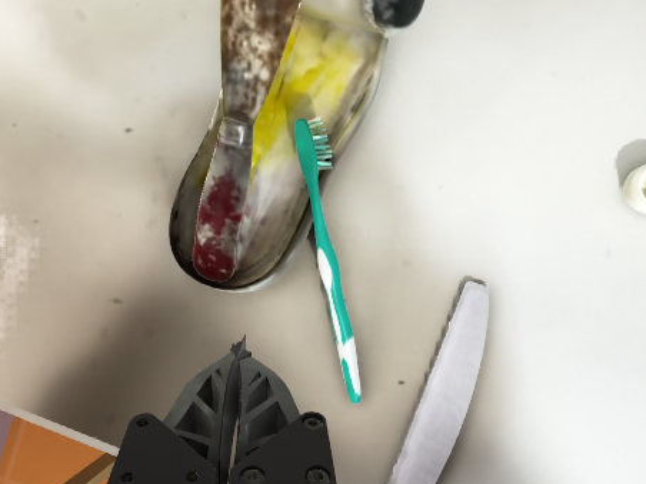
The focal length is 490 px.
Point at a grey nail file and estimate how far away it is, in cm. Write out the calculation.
Location: (466, 321)
Opposite edges: (416, 410), (461, 427)
Size in pixels = √((461 − 416)² + (427 − 410)²) = 48 px
True size ≈ 3.0 cm
Distance from the camera = focal length × true size / size in pixels = 490 × 3.0 / 48 = 30.6 cm
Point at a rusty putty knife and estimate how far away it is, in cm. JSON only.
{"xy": [243, 90], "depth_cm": 23.5}
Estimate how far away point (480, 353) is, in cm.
31.4
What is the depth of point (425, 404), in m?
0.317
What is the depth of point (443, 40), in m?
0.324
